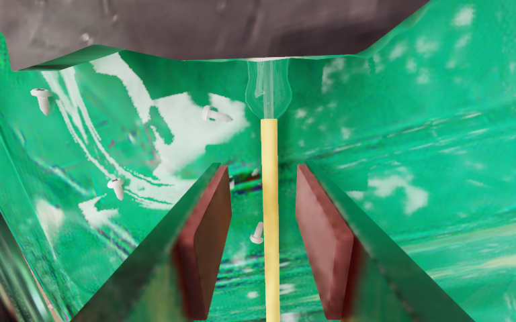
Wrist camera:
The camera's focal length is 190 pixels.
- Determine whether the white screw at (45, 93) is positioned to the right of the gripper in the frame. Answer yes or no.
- no
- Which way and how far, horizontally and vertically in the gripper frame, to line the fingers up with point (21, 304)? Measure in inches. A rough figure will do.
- left: 6 inches, then down: 3 inches
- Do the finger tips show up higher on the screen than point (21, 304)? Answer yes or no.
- yes
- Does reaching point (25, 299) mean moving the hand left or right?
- left
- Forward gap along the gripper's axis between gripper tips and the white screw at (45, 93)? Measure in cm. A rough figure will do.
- 2 centimetres
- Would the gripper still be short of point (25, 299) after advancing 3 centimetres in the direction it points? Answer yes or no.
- no
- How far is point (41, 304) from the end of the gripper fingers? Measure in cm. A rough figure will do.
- 17 centimetres
